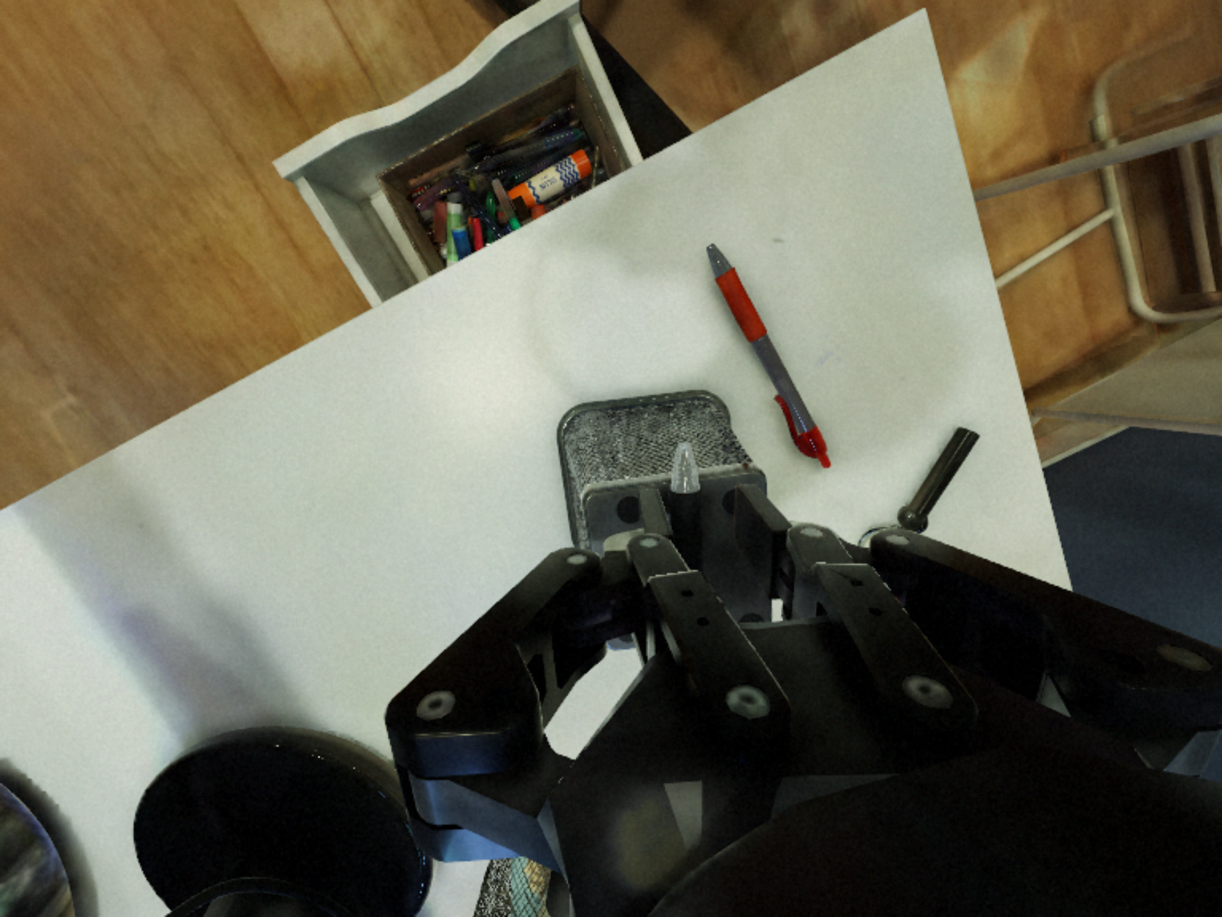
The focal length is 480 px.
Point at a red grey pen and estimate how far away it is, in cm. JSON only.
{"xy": [786, 387], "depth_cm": 26.7}
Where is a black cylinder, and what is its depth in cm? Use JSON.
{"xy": [945, 473], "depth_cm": 28.5}
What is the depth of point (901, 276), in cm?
26.5
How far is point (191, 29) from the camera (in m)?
0.810
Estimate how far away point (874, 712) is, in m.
0.072
